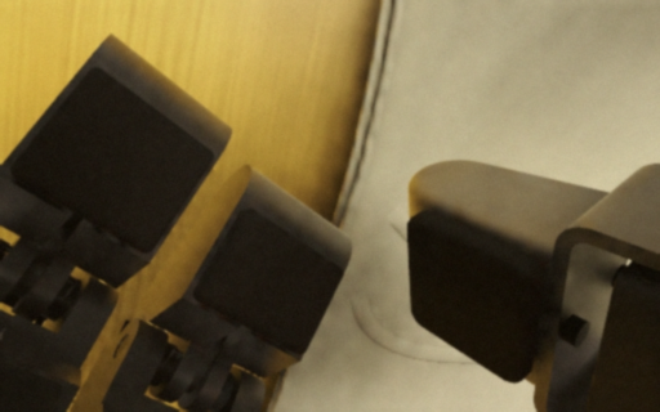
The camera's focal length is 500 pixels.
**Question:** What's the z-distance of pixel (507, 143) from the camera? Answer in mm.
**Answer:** 195 millimetres from the camera.

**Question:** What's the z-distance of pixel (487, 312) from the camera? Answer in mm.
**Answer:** 69 millimetres from the camera.

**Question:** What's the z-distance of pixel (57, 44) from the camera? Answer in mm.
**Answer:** 193 millimetres from the camera.

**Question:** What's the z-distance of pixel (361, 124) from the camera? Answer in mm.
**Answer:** 166 millimetres from the camera.

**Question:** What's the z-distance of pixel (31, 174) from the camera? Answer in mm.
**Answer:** 63 millimetres from the camera.

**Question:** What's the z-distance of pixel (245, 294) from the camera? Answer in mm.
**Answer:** 74 millimetres from the camera.

